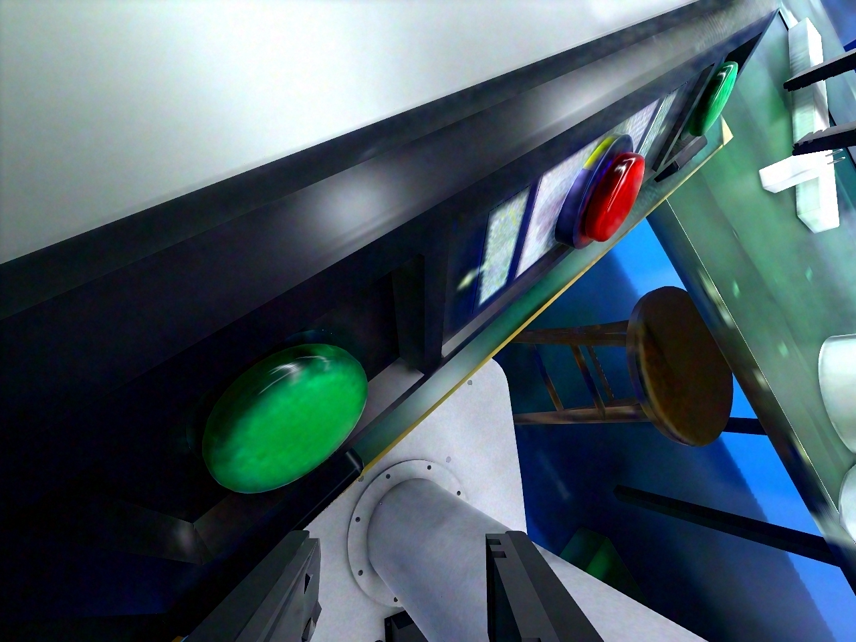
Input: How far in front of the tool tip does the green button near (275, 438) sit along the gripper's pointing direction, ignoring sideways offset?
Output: About 0.5 inches.
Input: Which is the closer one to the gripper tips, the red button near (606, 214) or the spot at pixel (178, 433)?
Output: The spot at pixel (178, 433).
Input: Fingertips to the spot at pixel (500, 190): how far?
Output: About 3.6 inches.
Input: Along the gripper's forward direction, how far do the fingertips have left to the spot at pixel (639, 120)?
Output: About 2.9 inches.
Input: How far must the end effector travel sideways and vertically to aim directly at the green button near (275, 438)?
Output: 1.2 inches left and 0.9 inches up.
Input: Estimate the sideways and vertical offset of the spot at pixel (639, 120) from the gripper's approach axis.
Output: 3.9 inches right and 5.8 inches up.
